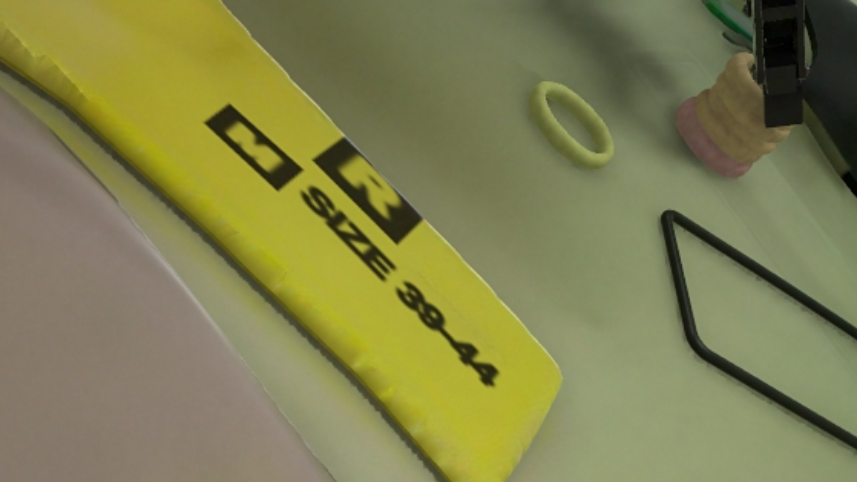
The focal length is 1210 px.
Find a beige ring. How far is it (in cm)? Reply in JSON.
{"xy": [742, 111], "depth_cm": 51.1}
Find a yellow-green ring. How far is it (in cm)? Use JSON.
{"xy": [594, 161], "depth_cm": 45.2}
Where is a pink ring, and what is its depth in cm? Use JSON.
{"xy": [686, 112], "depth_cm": 53.1}
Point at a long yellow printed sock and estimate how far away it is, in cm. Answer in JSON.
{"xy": [200, 102], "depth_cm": 32.0}
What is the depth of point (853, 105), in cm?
67.2
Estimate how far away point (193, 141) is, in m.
0.310
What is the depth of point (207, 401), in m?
0.233
